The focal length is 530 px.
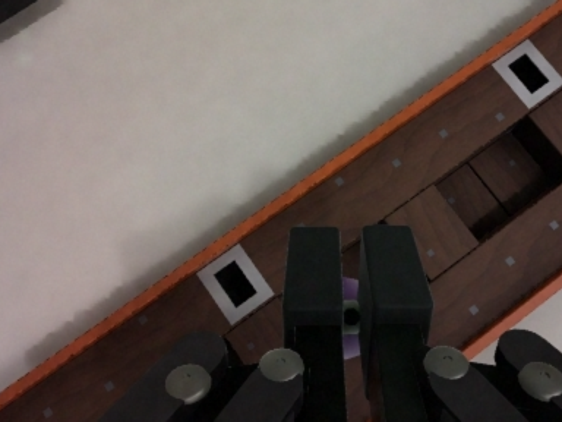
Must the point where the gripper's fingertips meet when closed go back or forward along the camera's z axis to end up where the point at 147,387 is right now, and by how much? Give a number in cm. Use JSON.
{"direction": "back", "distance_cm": 3.0}

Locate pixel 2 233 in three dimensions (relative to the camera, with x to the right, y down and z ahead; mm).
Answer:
(-96, 8, 189)

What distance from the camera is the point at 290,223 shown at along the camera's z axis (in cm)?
14.7

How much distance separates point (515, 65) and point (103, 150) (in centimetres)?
14.2

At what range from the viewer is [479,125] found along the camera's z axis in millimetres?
149

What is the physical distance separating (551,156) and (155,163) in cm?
13.0

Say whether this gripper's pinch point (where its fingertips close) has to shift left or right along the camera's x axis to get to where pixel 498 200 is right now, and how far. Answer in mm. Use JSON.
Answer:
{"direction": "right", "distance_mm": 56}

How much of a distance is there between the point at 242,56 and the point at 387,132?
7.6cm

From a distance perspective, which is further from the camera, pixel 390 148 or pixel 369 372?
pixel 390 148

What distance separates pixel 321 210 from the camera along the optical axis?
147mm

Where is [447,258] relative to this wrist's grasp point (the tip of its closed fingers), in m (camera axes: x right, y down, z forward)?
(0.034, 0.004, 0.056)

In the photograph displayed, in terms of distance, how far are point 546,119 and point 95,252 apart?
0.15 meters

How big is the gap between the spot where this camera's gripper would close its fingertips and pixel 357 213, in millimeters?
61

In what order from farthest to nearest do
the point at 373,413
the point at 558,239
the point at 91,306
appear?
the point at 91,306, the point at 558,239, the point at 373,413

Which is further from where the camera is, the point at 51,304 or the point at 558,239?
the point at 51,304

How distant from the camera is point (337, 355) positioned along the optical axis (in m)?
0.06

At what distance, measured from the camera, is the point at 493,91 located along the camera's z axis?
0.15 metres

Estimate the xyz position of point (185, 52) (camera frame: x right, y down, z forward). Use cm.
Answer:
(-3.5, -5.9, 19.9)

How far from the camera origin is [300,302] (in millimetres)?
66

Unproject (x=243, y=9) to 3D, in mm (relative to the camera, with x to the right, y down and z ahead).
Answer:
(-14, -76, 201)

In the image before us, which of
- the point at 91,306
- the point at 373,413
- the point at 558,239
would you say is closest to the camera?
the point at 373,413

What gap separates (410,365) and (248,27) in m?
0.17

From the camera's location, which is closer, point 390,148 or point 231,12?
point 390,148

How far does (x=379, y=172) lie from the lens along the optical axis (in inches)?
5.84

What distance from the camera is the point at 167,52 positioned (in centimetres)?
19.9

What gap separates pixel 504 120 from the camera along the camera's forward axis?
149 mm

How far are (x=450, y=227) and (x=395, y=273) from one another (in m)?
0.08
